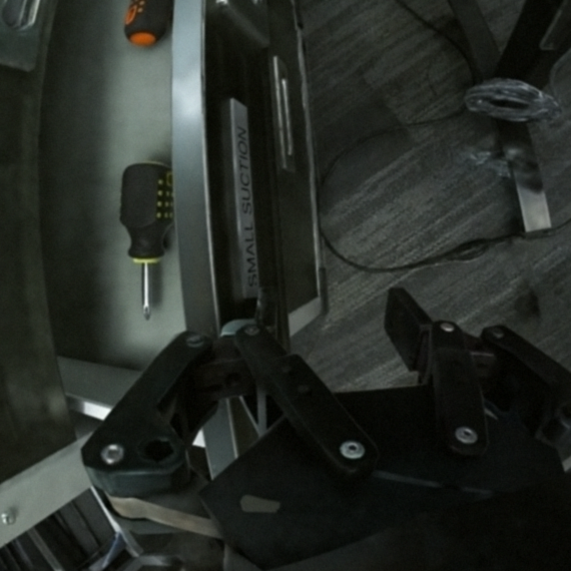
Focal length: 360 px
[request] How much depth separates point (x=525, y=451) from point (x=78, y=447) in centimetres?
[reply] approx. 11.4 centimetres
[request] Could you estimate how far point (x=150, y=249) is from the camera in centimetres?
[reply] approx. 20.5 centimetres
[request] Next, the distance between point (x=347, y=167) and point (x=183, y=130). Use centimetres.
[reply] approx. 75.7 centimetres
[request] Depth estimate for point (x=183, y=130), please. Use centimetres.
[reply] approx. 13.0 centimetres
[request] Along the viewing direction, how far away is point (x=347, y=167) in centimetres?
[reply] approx. 82.7 centimetres
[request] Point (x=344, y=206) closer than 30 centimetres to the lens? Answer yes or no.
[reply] no
